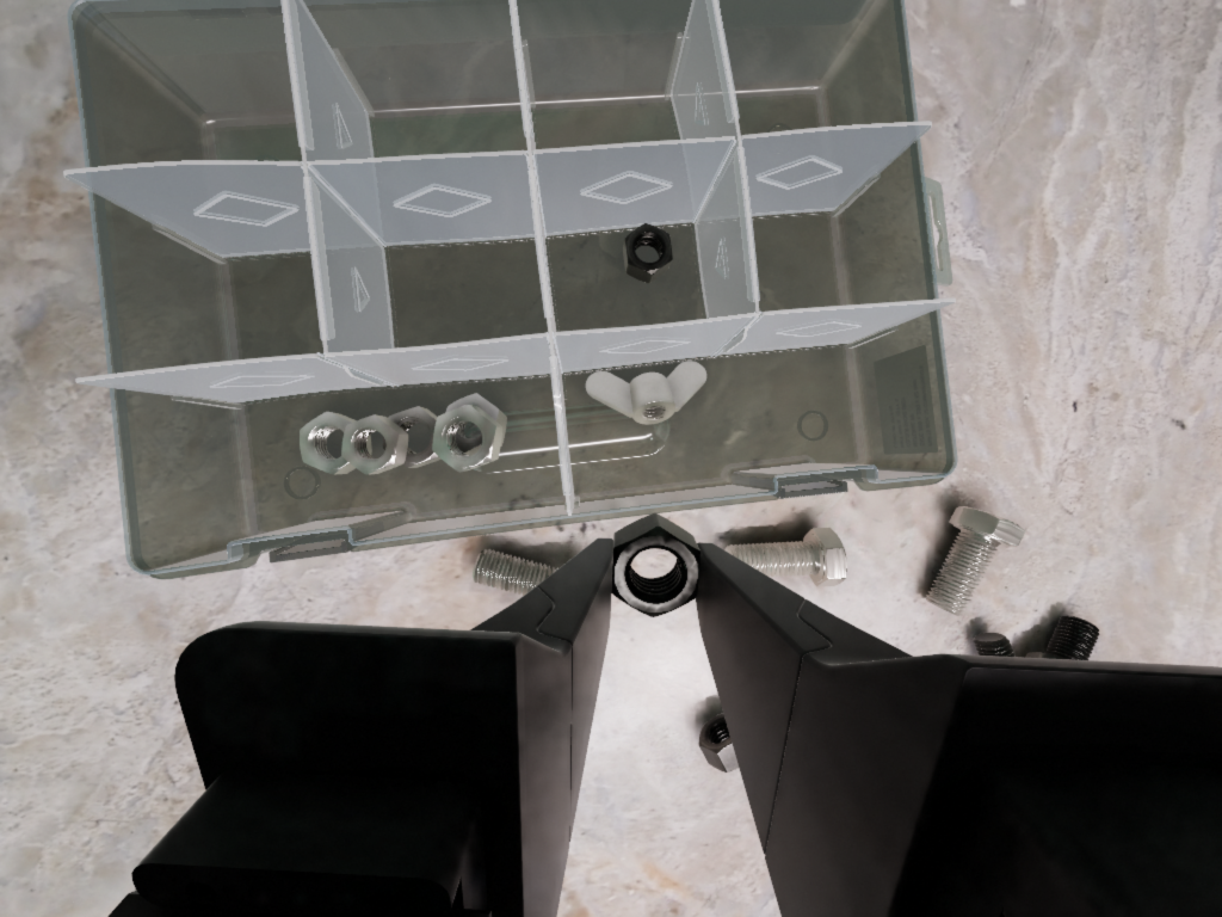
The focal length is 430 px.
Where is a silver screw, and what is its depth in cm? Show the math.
Location: (981, 530)
Edge pixels: (945, 609), (993, 514)
Size in the image = √((993 − 945)² + (609 − 514)²) = 106 px
Actual size ≈ 4.9 cm
Distance = focal length × actual size / size in the image = 430 × 4.9 / 106 = 19.9 cm
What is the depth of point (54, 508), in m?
0.19
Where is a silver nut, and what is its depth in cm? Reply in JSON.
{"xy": [314, 456], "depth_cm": 17.9}
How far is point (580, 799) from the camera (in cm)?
20.1
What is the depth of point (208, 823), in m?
0.03
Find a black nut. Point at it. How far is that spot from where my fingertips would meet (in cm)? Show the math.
Where the fingertips would meet: pixel (647, 563), depth ≈ 10.9 cm
Black nut: pixel (653, 533), depth ≈ 9.8 cm
Forward = object depth − fingertip depth = 9.8 − 10.9 = -1.1 cm
Right of the fingertips ≈ 0.1 cm
Down from the fingertips ≈ -0.9 cm
Total distance = √(forward² + right² + down²) = √((-1.1)² + 0.1² + (-0.9)²) = 1.4 cm
